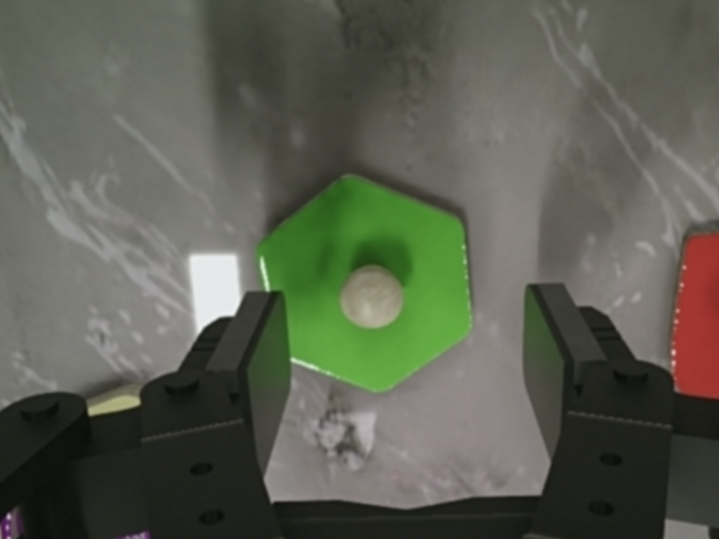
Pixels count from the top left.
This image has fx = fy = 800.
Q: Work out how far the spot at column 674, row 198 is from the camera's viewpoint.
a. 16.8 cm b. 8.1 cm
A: a
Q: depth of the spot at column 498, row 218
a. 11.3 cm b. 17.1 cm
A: b
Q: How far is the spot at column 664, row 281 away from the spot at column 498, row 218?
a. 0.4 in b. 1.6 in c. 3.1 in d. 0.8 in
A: b
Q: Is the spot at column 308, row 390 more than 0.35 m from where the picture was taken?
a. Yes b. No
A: b
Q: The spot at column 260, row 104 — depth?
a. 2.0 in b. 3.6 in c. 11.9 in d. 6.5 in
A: d
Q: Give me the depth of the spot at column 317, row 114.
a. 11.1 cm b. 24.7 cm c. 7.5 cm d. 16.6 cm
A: d
